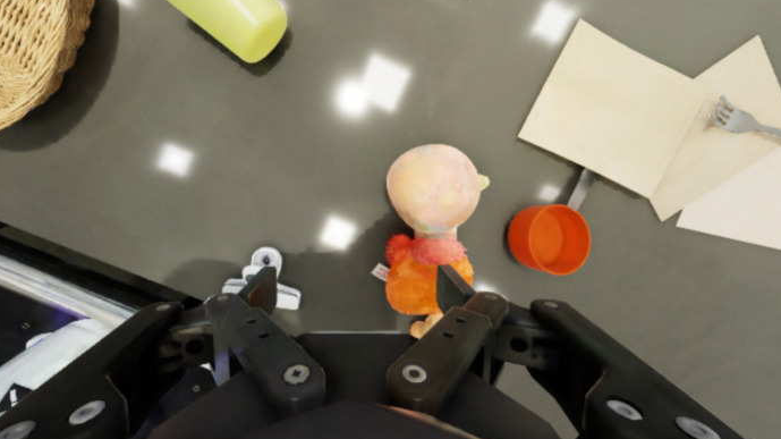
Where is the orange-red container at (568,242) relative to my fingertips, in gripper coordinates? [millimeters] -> right: 235, down: 20 and forward: 145
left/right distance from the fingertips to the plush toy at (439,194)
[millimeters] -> right: 70
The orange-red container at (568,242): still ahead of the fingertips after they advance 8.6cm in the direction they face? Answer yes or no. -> Yes
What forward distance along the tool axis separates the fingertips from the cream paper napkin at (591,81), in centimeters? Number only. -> 14.6
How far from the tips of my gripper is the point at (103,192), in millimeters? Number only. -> 319
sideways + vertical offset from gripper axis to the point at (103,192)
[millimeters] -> left: 280 and up: 36
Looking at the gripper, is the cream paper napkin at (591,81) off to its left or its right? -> right
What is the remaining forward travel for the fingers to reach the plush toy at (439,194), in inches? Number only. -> 3.1
